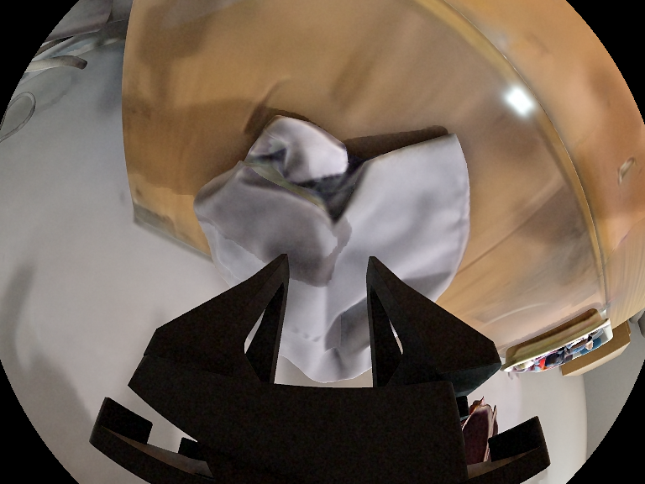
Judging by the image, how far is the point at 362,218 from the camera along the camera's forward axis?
0.125 m

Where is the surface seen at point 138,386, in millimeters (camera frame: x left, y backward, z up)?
(40, -33, -31)

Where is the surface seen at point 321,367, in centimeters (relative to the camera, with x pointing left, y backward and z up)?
(0.1, -18.4, -10.8)

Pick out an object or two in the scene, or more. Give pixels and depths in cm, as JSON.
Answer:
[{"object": "white tray", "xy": [570, 335], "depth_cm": 23.5}]

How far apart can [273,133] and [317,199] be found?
4.4cm

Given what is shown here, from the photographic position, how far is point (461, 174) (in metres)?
0.112

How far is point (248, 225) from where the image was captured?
120 mm

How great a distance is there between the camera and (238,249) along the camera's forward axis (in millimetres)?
151

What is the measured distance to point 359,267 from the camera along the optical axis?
143 mm

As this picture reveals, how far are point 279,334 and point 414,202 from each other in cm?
9.7

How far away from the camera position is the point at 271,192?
0.109 meters

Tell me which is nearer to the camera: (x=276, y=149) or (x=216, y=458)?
(x=216, y=458)

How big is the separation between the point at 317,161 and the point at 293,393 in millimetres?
105

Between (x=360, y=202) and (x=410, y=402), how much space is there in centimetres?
9.7

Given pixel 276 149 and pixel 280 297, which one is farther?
pixel 276 149

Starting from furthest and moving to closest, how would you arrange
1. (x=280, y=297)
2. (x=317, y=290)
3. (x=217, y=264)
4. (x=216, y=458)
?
(x=217, y=264), (x=317, y=290), (x=280, y=297), (x=216, y=458)

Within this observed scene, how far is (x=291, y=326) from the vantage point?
0.488 feet

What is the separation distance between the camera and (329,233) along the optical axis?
11.7cm
